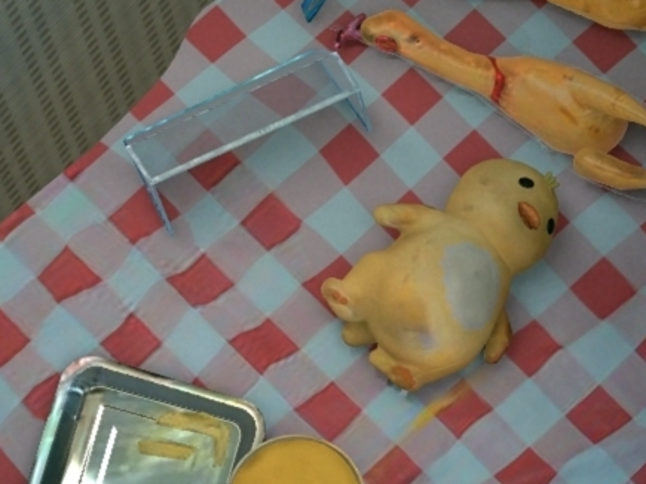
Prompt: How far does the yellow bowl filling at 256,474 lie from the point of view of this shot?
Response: 2.75 metres

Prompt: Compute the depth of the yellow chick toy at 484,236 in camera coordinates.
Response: 2.78 metres

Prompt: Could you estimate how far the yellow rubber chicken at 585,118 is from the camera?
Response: 2.84 metres

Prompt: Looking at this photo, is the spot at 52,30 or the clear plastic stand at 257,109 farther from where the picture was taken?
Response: the spot at 52,30

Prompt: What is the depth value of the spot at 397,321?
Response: 2.75 metres

